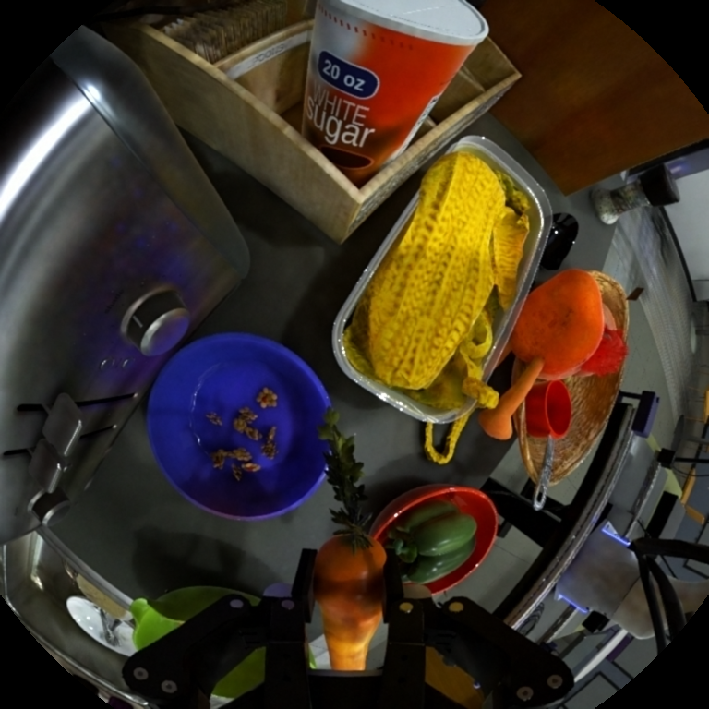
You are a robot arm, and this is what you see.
Estimate the straight-line distance from the gripper tips to the red measuring cup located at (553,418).
266mm.
